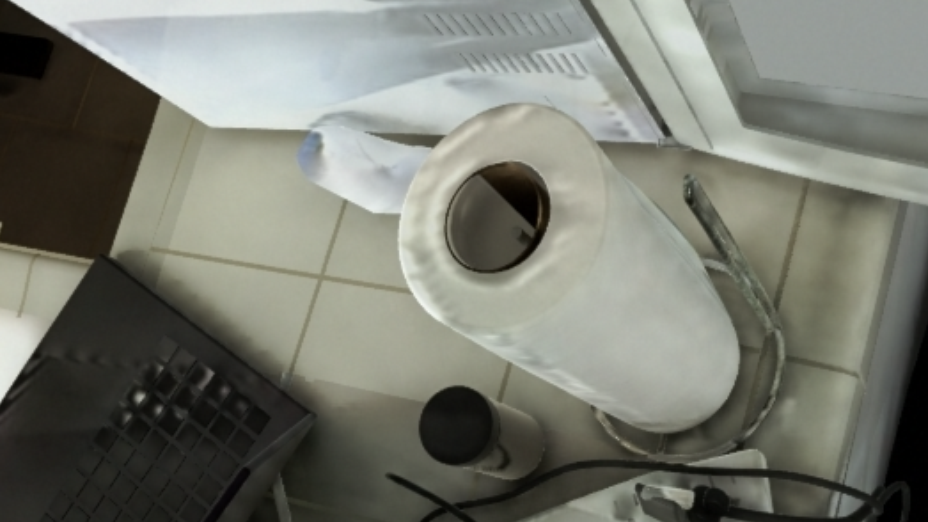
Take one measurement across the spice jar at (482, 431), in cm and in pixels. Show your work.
True span ≈ 4.1 cm
Opposite edges: (470, 469), (493, 399)
Span in the image = √((493 - 470)² + (469 - 399)²) = 74 px
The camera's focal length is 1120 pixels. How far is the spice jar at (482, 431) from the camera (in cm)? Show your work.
Depth = focal length · true span / span in the image = 1120 · 4.1 / 74 = 62.1 cm
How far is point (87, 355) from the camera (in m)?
0.814
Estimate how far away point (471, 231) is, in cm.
44.8
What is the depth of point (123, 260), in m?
0.844
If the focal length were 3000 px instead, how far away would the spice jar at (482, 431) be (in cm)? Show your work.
Depth = focal length · true span / span in the image = 3000 · 4.1 / 74 = 166.2 cm
